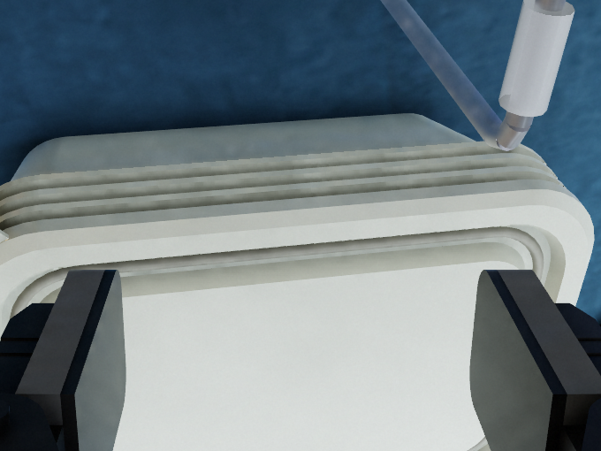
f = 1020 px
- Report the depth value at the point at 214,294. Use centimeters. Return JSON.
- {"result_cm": 26.7}
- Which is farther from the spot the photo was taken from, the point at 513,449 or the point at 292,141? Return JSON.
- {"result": "point at 292,141"}
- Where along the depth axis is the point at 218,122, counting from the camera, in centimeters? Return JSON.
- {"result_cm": 33.3}
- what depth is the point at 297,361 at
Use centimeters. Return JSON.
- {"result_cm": 28.8}
